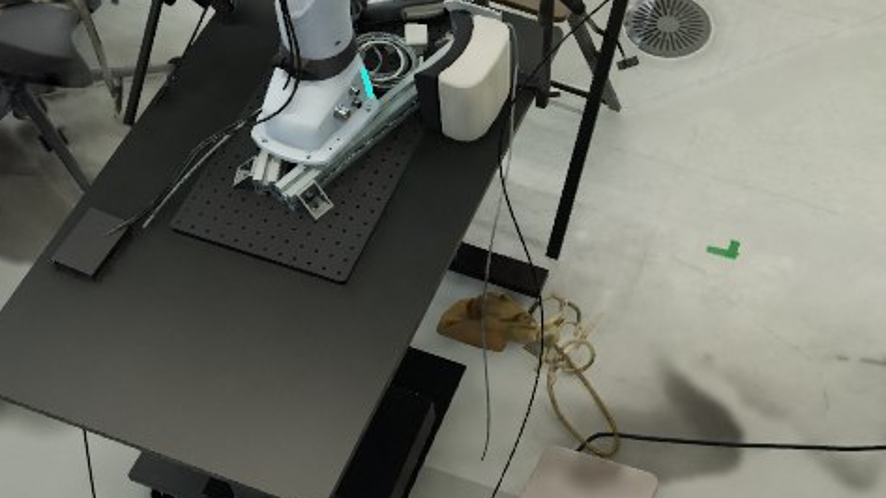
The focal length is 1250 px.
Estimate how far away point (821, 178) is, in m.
3.033
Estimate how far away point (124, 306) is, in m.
1.931
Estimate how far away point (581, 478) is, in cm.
256.4
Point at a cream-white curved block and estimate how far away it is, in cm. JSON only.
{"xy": [476, 100], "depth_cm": 203.6}
